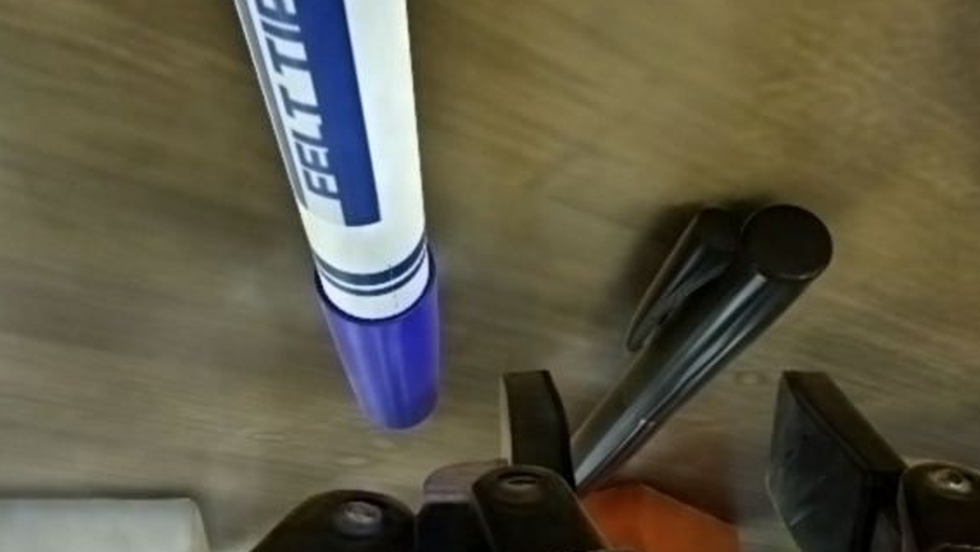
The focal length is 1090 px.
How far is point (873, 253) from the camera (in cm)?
16.1
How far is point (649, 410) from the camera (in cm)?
18.6
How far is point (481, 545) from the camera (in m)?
0.13
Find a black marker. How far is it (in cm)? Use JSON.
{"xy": [590, 454], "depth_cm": 21.5}
